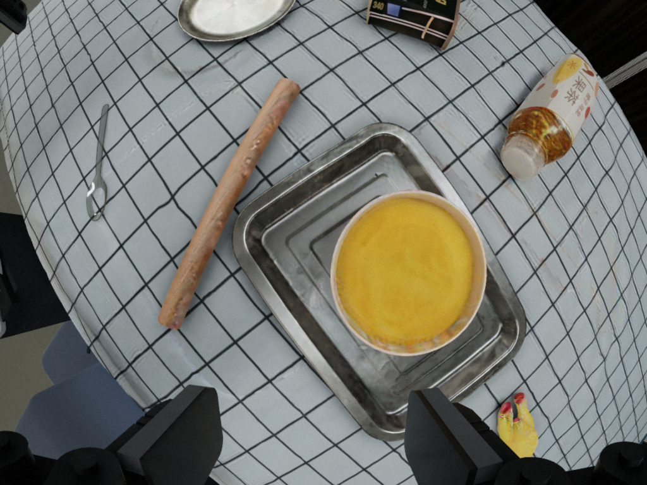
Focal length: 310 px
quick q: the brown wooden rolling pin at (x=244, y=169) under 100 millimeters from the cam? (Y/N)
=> N.
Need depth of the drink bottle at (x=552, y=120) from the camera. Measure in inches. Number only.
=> 8.2
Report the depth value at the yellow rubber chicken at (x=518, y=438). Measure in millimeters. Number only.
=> 235
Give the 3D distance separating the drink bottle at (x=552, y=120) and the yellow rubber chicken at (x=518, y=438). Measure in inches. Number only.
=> 12.6
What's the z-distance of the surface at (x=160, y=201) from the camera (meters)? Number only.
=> 0.259
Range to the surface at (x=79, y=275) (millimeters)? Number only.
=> 255
